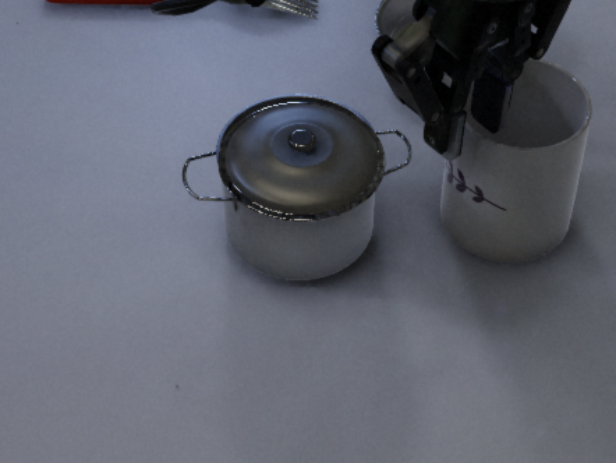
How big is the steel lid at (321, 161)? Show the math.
Actual span ≈ 9.6 cm
Edges: (217, 161), (385, 161)
Span in the image = 385 − 217 = 168 px
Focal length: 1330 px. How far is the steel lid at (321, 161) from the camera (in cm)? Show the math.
Distance = focal length × actual span / span in the image = 1330 × 9.6 / 168 = 76.0 cm
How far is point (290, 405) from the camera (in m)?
0.731
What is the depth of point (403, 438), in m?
0.721
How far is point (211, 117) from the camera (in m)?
0.879
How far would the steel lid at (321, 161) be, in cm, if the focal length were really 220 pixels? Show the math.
Distance = focal length × actual span / span in the image = 220 × 9.6 / 168 = 12.6 cm
